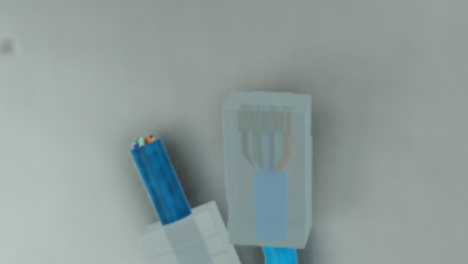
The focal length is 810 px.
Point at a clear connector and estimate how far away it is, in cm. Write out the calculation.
Position in the image: (270, 130)
Opposite edges: (266, 91), (266, 246)
Span in pixels = 246 - 91 = 155 px
Real span ≈ 2.3 cm
Depth = focal length * real span / span in pixels = 810 * 2.3 / 155 = 12.0 cm
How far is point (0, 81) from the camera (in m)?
0.12
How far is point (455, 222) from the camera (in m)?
0.13
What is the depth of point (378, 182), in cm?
12.9
